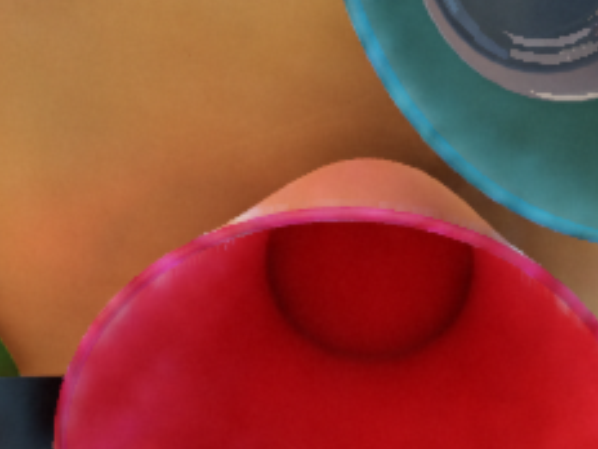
> What's the z-distance of the surface at (x=39, y=91) from the camera?
Roughly 0.158 metres.
> Which sits in front relative to the camera, the surface at (x=540, y=344) or the surface at (x=274, y=432)?
The surface at (x=540, y=344).
> How far into the scene is the surface at (x=122, y=171), counting from the camera?
That's 0.161 metres.
> Estimate the distance from the camera to the surface at (x=130, y=76).
The depth is 0.154 metres.
> How far does the surface at (x=356, y=416) lie from the point of view of this shot?
The camera is 0.145 metres from the surface at (x=356, y=416).
> Please give distance of the surface at (x=39, y=91) from the surface at (x=356, y=416).
~0.101 metres
> How far is the surface at (x=130, y=76) from the surface at (x=122, y=171)?
About 0.022 metres apart.
> Work out how far the surface at (x=545, y=156) is from the camera's viewpoint.
Depth: 0.084 metres.
